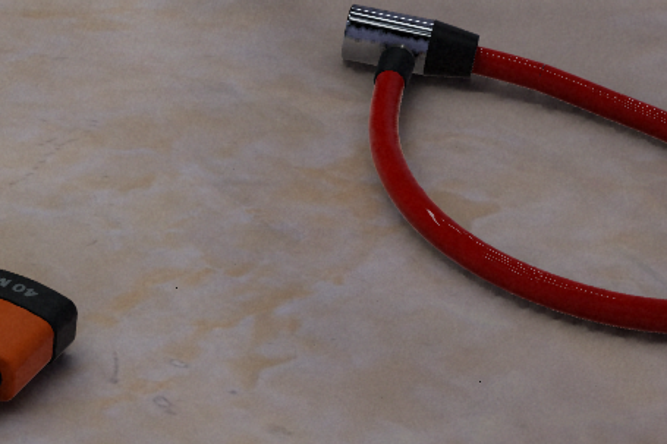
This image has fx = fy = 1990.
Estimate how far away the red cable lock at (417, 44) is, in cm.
88.3
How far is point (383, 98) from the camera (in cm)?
83.8
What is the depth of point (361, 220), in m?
0.773
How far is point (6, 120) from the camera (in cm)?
80.9
